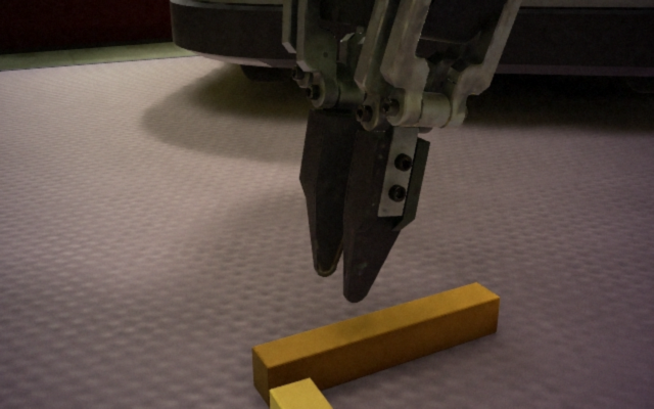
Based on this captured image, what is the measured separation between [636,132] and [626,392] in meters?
0.383

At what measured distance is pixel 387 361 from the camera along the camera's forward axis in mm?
259

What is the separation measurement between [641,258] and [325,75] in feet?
0.713

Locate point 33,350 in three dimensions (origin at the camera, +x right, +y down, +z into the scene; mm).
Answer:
(-120, 59, 274)

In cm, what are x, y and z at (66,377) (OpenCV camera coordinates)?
(-9.9, 6.6, 25.7)

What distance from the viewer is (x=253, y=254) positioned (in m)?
0.356

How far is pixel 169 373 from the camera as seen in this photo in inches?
10.20

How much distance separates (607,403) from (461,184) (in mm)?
230

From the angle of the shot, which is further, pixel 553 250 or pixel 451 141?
pixel 451 141

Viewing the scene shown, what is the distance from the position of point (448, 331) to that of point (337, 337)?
1.92 inches

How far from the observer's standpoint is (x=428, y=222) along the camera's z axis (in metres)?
0.395

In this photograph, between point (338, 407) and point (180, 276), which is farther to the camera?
point (180, 276)

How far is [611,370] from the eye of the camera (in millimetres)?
260

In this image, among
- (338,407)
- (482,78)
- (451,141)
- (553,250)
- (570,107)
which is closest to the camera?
(482,78)

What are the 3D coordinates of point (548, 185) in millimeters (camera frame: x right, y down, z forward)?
(149, -13, 452)

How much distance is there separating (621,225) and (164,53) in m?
0.777

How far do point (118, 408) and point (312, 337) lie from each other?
7.4 centimetres

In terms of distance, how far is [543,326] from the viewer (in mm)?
289

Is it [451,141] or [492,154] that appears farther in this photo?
[451,141]

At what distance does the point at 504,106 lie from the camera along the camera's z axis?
66.1 cm

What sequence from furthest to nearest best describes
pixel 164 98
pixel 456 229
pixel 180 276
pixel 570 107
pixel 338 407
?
1. pixel 164 98
2. pixel 570 107
3. pixel 456 229
4. pixel 180 276
5. pixel 338 407

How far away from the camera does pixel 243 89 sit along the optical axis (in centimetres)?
74.1

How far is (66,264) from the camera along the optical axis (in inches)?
13.63
